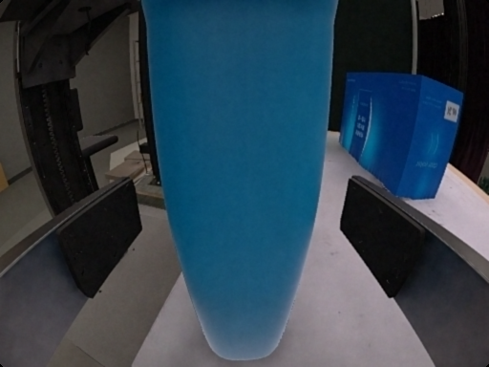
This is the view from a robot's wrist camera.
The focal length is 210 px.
required lateral move for the blue open cardboard box at (406,128): Right.
required lateral move for the surface at (88,8): Left.
required lateral move for the surface at (361,92): Right.
required lateral move for the surface at (345,143): Right.
